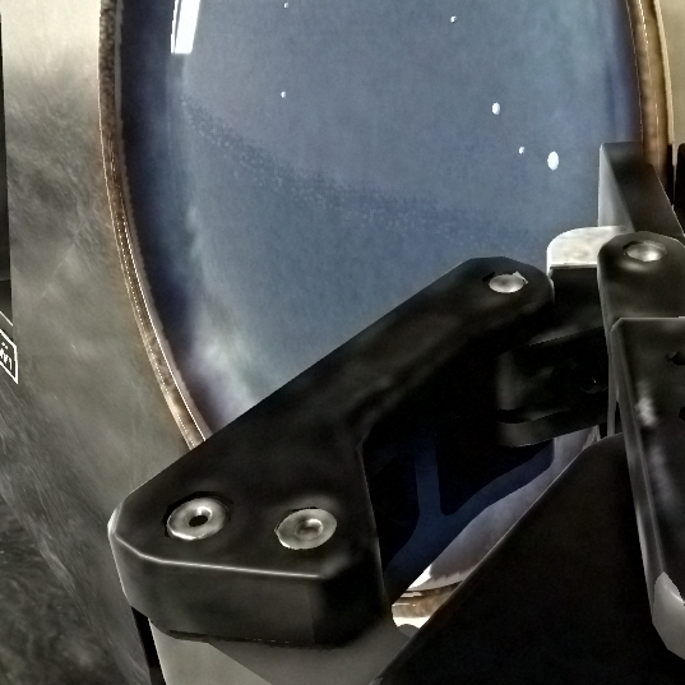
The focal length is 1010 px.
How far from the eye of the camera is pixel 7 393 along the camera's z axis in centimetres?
89.4

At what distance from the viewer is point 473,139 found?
0.21 metres

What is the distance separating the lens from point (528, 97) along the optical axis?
19.1 centimetres

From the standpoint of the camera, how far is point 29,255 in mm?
784

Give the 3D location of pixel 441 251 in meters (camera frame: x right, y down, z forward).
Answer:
(0.023, -0.020, 0.222)

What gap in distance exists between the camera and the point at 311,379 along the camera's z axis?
0.11 meters

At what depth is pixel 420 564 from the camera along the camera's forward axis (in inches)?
4.66

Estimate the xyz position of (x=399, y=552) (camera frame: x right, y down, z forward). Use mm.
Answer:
(7, 23, 114)

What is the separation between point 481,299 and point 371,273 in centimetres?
12.9

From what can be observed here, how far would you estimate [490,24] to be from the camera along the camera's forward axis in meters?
0.20

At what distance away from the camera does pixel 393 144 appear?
0.23 m

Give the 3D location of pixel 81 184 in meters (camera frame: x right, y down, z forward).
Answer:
(-0.162, -0.103, 0.672)

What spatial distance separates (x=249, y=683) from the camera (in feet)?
0.30
